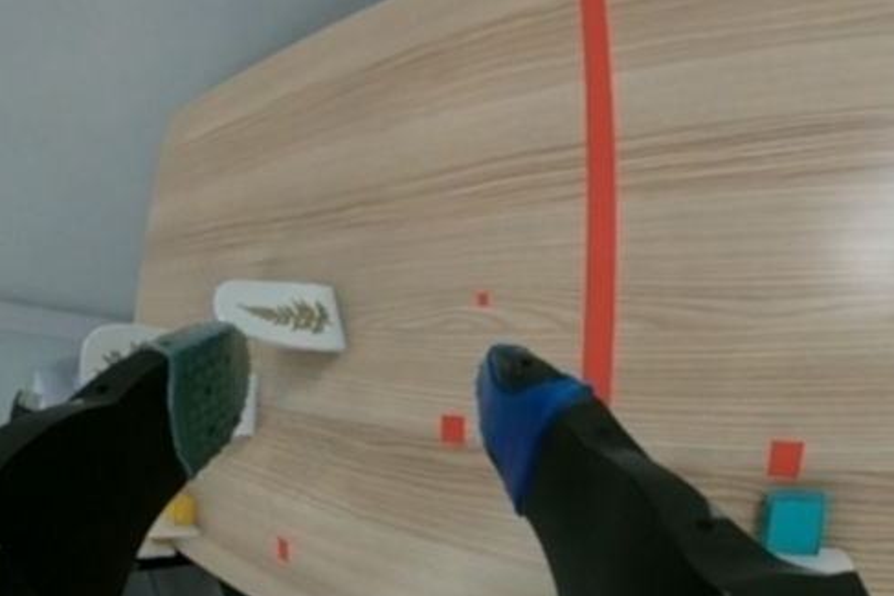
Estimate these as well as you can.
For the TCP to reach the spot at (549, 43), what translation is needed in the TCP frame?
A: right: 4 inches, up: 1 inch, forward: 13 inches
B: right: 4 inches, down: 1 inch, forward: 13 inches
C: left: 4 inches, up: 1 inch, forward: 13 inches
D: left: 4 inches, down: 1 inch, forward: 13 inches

A

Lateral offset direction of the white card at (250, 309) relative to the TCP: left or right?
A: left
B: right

A

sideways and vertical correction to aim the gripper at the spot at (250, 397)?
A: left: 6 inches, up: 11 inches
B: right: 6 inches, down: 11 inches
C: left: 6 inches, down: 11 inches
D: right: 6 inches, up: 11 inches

C

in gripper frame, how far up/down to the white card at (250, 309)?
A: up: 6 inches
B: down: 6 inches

B

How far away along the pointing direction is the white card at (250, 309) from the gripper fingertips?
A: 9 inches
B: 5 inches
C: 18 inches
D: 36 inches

A

